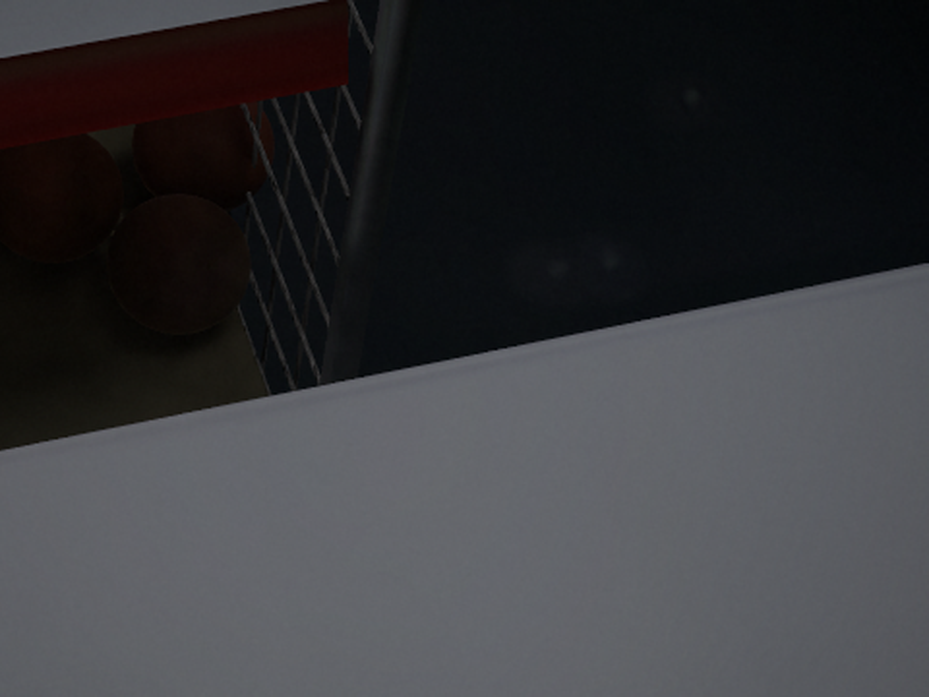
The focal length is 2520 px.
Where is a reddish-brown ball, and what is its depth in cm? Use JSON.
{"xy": [159, 277], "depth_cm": 131.5}
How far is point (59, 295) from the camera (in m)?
1.38
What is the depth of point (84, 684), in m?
0.86
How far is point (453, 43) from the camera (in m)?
2.15
